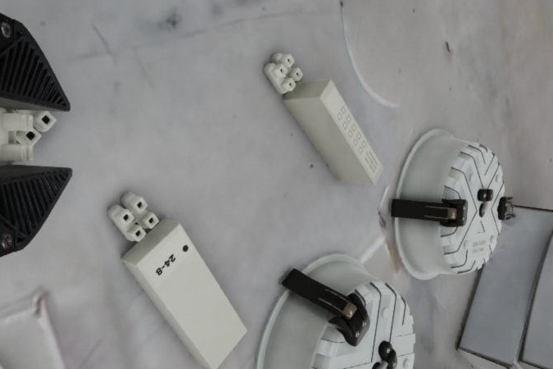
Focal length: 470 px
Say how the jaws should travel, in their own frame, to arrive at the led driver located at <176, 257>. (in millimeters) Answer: 41 mm to the right, 66 mm down and 77 mm forward
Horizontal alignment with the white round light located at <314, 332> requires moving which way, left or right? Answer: Right
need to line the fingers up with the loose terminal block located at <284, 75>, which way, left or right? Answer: Right
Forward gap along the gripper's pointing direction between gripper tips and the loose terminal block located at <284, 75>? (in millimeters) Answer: 141 mm
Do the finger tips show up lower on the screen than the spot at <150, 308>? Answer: No
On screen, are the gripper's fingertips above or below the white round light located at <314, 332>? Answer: Above
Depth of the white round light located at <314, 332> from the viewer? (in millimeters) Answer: 334 mm
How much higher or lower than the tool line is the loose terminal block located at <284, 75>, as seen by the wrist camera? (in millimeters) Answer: 46 mm up
